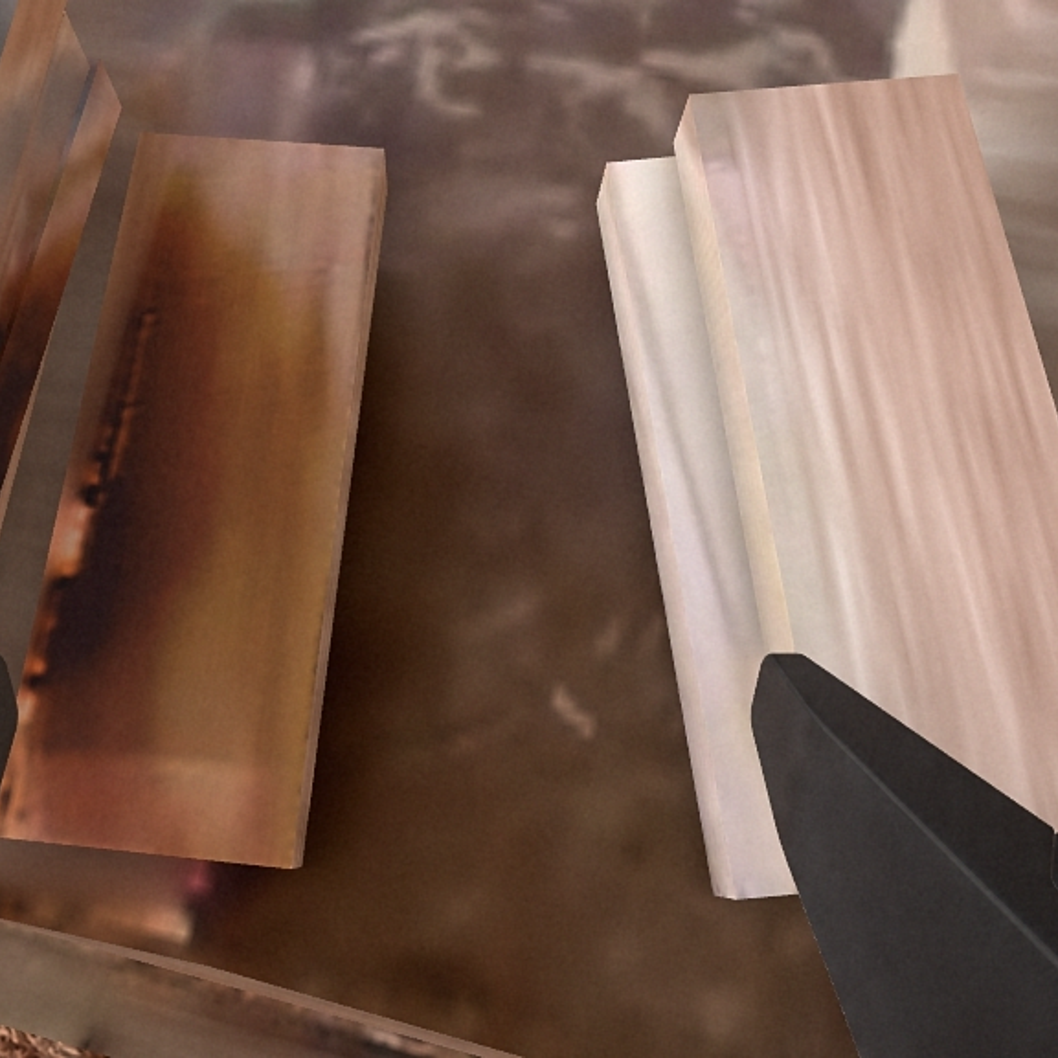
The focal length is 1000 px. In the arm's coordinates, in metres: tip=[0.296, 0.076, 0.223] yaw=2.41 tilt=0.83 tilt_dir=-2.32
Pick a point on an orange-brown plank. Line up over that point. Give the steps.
Orange-brown plank: at (254, 267)
Going straight down, the gripper lands at: (385, 766)
Error right in the image: about -0.038 m
Error up in the image: about 0.134 m
Image right, in the arm's axes = (cos(yaw), sin(yaw)) = (cos(2.41), sin(2.41)) = (-0.744, 0.668)
Image up, in the arm's axes = (-sin(yaw), cos(yaw)) = (-0.668, -0.744)
Move = error right * image right + error up * image up = -0.038 * (-0.744, 0.668) + 0.134 * (-0.668, -0.744) = (-0.061, -0.125) m
New position = tip + move = (0.296, 0.076) + (-0.061, -0.125) = (0.235, -0.049) m
Length of the move = sqrt((-0.061)^2 + (-0.125)^2) = 0.139 m
Lined up before the move (within 0.02 m)? 0.139 >= 0.02, so no
